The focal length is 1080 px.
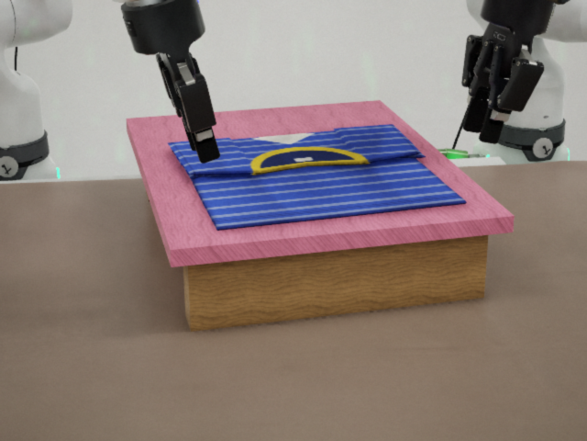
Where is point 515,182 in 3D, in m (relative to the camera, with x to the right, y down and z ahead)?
(0.332, -0.057, 1.605)

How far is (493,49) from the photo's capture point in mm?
1169

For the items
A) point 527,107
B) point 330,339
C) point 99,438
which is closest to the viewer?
point 99,438

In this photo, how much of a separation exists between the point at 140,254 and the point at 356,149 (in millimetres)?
305

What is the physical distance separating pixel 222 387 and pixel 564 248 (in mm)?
537

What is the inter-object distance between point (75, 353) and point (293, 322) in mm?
239

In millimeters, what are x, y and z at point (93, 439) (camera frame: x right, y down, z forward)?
(-182, 199, 980)

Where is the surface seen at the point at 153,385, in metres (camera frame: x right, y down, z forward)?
(-0.139, 0.163, 1.068)

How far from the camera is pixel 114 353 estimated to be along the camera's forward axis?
112.9 centimetres

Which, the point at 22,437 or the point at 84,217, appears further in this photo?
the point at 84,217

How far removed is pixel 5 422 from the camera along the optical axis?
100.8 centimetres

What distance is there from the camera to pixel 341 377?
108.1 cm

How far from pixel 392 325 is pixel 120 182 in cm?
59.2

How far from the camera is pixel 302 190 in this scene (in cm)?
125.4

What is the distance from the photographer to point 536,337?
1.16 m

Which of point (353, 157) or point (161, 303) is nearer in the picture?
point (161, 303)

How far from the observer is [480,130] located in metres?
1.22

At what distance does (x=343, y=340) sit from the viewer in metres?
1.15

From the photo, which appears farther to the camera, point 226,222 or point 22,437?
point 226,222

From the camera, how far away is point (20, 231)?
1.44 meters

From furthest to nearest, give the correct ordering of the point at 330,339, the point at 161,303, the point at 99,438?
the point at 161,303 > the point at 330,339 > the point at 99,438

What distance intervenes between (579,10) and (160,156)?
678 millimetres

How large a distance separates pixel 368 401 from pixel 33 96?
86.1 cm
